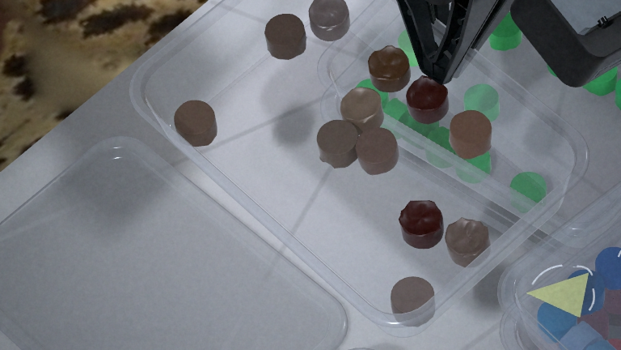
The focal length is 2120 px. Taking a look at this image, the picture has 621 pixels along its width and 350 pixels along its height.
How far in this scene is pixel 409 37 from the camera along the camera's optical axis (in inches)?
34.90

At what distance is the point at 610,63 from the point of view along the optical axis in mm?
788

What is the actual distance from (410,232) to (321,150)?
0.06m

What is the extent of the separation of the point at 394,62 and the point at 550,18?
13.4 cm

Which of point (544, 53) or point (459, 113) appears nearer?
point (544, 53)

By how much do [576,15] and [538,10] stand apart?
18mm

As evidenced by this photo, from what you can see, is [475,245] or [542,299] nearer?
[475,245]

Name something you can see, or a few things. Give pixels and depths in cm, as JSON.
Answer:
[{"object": "brown sweet", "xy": [336, 26], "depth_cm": 91.6}]

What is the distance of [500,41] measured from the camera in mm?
1073

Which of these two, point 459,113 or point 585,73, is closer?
point 585,73

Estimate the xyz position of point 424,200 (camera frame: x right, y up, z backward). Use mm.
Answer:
(46, -10, -864)

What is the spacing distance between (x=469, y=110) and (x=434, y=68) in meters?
0.02

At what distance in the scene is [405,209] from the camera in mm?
863

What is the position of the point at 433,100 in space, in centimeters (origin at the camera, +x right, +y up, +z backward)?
(5.1, 3.1, -89.1)

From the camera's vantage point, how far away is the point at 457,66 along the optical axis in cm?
88.0

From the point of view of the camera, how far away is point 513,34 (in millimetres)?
1070

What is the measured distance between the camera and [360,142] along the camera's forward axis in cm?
88.2

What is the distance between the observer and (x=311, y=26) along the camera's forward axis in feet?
3.03
